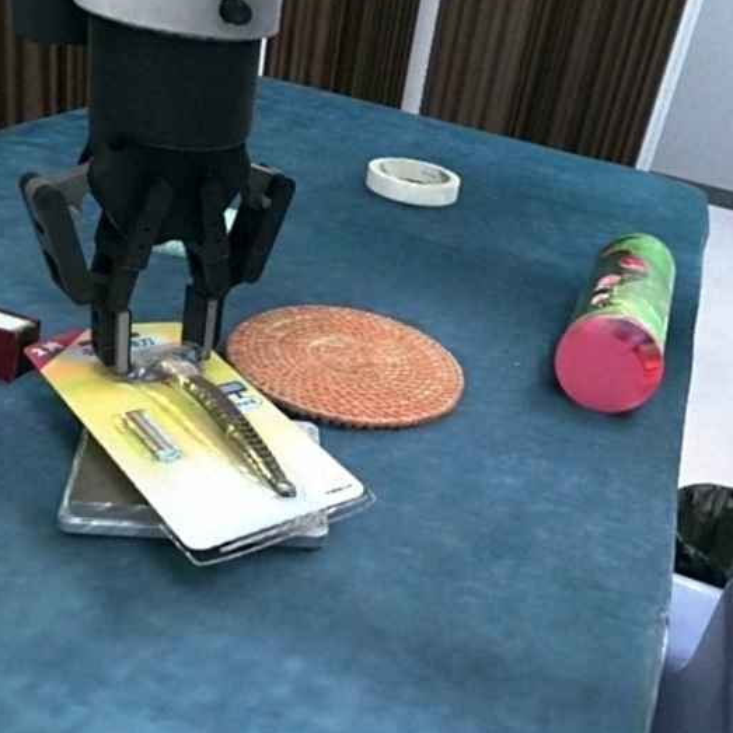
Query: What distance is the yellow razor package at x=198, y=473 from the camera at? In centimeters, please. Reply in plain English.
Result: Looks like 42.3 centimetres.
Query: Straight-line distance, the green cylindrical can at x=635, y=268 to the yellow razor package at x=198, y=473? In centimeters, please. Reply in plain English.
Result: approx 40.7 centimetres
Query: farther from camera: the point at x=349, y=398 or the point at x=491, y=604? Reply in plain English.
Result: The point at x=349, y=398 is the farther one.
Query: Need the farther of the white tape roll at x=386, y=175 and the green cylindrical can at x=635, y=268 from the camera. Reply in plain English.
Result: The white tape roll is further.
Query: Next: the point at x=55, y=552 or the woven round coaster at x=398, y=372, which is closer to the camera? Reply in plain English.
Result: I'd say the point at x=55, y=552.
